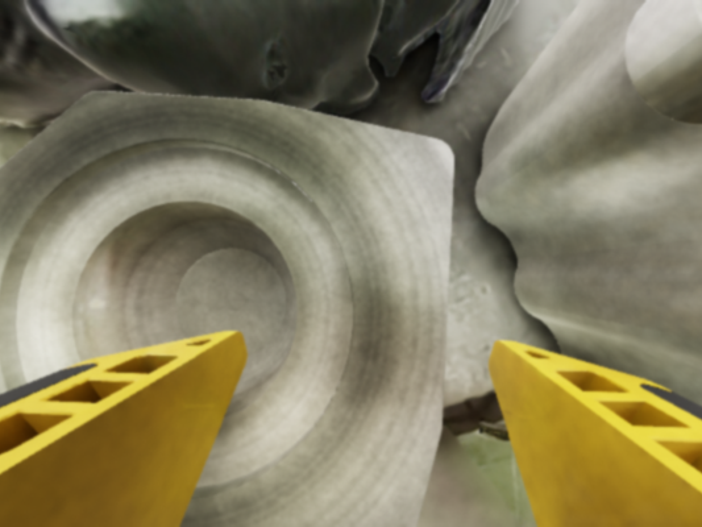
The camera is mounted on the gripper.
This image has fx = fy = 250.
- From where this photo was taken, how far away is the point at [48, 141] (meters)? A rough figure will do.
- 0.10 meters.
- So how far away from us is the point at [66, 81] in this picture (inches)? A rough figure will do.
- 7 inches.
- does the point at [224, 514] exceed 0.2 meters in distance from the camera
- No.
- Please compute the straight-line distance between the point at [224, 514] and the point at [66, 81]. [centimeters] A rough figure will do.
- 24 centimeters.
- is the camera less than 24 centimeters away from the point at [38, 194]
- Yes.
